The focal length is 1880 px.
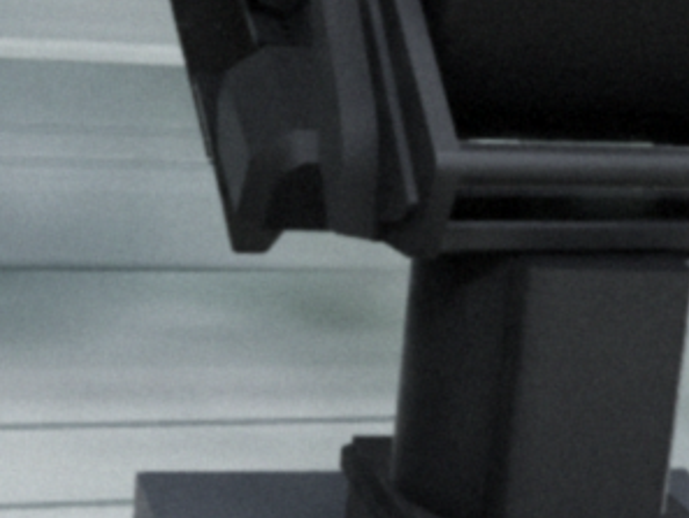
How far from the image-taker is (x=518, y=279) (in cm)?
34.8

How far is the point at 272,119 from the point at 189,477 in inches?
3.45

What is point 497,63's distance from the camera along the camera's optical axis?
1.160 feet

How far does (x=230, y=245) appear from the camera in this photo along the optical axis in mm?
560

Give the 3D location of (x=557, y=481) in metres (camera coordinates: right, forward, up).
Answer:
(0.040, 0.355, -0.042)

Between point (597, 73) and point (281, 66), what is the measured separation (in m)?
0.122

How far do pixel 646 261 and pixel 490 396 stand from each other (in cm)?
3.9

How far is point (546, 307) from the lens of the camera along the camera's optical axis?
0.345 meters

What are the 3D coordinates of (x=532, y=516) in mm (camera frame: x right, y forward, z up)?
(35, 355, -49)

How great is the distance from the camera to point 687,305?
35.3cm

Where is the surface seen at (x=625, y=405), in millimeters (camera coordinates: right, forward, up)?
(53, 354, -28)

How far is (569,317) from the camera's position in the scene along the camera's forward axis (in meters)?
0.347

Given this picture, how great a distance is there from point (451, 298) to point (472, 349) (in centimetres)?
1.1

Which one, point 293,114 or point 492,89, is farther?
point 293,114

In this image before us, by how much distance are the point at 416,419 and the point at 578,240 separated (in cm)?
5.0

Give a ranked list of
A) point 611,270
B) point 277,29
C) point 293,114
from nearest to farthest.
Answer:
point 611,270 < point 293,114 < point 277,29

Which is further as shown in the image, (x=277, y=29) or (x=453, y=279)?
(x=277, y=29)

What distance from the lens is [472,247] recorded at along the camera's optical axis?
34.4 centimetres

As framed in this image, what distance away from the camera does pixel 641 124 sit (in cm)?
37.9

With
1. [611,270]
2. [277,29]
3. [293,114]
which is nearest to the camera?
[611,270]

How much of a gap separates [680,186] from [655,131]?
34 millimetres

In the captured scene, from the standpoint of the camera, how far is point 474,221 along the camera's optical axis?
34.4 cm

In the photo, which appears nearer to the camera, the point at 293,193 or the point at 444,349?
the point at 444,349
